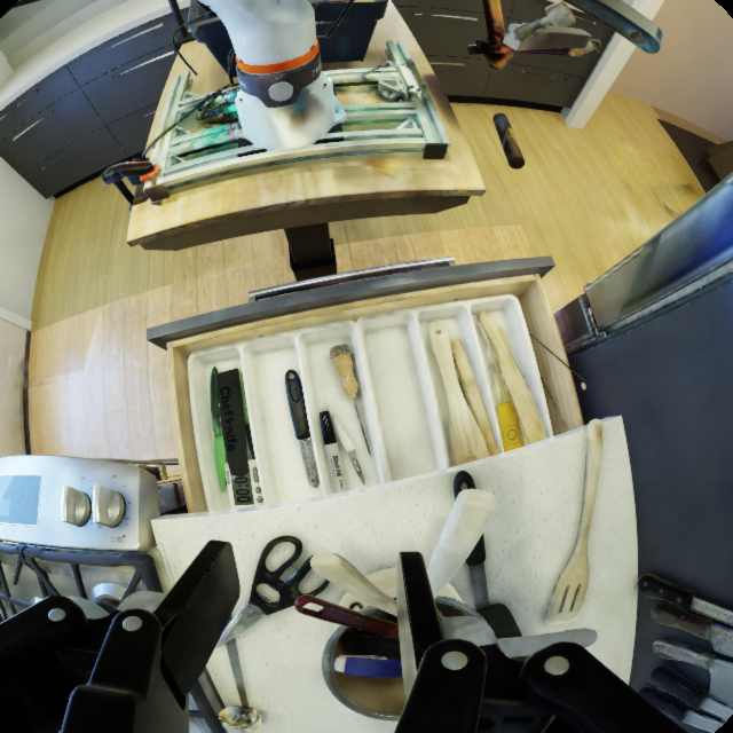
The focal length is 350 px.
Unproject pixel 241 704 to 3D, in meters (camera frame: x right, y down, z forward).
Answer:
(-0.181, 0.489, 0.309)

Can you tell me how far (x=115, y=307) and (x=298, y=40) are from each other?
1562 mm

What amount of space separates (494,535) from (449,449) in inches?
7.40

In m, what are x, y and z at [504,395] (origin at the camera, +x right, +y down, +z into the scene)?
(0.235, 0.050, 0.561)

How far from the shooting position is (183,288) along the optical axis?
1392 mm

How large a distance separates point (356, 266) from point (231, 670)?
1.395 meters

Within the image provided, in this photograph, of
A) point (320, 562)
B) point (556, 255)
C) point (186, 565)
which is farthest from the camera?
point (556, 255)

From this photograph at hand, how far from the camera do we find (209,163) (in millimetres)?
459

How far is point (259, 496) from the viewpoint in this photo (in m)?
0.509

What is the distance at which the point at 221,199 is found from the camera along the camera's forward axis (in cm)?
47.8

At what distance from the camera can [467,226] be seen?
1.490m

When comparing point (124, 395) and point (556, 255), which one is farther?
point (556, 255)

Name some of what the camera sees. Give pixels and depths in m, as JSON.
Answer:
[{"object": "white utensil tray", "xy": [273, 434], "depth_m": 0.545}, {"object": "open drawer", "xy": [199, 335], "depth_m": 0.489}, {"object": "wooden spatulas", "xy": [469, 449], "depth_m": 0.504}, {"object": "black scissors", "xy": [288, 591], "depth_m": 0.346}, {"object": "red handled spatula", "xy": [332, 611], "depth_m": 0.243}]

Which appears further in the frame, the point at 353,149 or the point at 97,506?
the point at 353,149

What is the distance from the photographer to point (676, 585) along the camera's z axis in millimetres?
270

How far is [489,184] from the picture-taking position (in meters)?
1.552

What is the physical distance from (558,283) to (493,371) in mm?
1190

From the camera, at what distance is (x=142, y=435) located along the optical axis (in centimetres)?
125.3
